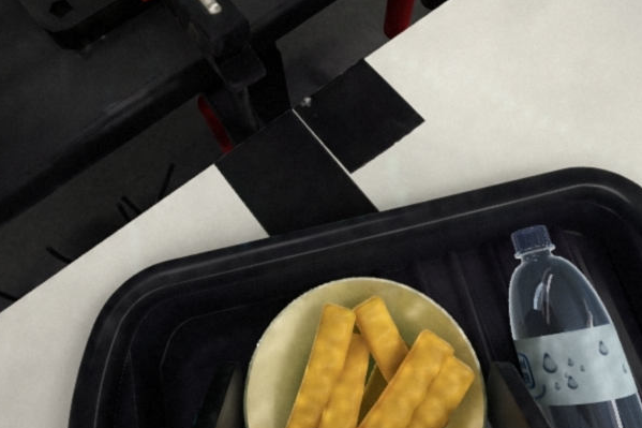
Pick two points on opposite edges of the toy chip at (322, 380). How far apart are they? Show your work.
True span ≈ 1.1 cm
Edge pixels: (304, 374), (334, 384)
Span in the image = √((334 − 304)² + (384 − 374)²) = 32 px
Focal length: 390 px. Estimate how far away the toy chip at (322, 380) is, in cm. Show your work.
Depth = focal length × true span ÷ span in the image = 390 × 1.1 ÷ 32 = 13.4 cm
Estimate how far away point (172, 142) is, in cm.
107.9
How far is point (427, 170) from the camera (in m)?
0.199
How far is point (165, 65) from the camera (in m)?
0.194
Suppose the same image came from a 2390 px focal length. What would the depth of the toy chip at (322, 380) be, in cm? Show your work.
Depth = focal length × true span ÷ span in the image = 2390 × 1.1 ÷ 32 = 82.2 cm
